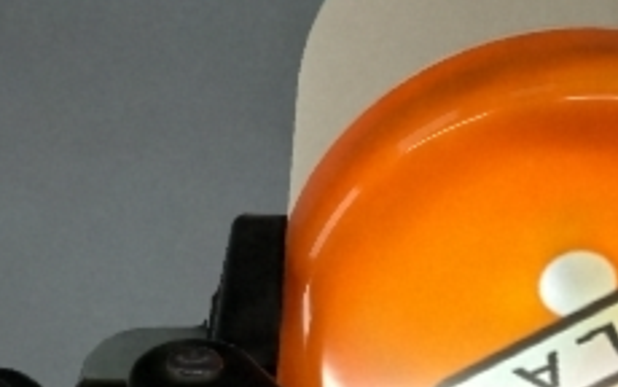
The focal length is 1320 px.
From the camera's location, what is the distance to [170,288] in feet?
0.99

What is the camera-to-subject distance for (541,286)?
145mm

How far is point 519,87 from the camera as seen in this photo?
13.7 centimetres

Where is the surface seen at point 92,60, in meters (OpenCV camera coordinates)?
(-0.045, -0.028, 0.278)

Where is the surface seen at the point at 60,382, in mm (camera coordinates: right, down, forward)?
(-59, 45, 314)

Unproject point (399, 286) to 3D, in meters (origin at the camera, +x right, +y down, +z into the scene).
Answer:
(0.010, 0.010, 0.145)

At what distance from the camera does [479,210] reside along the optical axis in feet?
0.46

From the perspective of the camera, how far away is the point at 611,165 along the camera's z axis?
13.8cm

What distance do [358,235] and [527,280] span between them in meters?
0.02

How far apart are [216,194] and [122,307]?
1.45 inches

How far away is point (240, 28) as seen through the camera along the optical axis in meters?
0.28

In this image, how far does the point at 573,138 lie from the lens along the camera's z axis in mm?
137

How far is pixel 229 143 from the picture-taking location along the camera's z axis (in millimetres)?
286

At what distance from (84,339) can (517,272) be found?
0.600 ft

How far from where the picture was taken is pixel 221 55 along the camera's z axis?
277mm
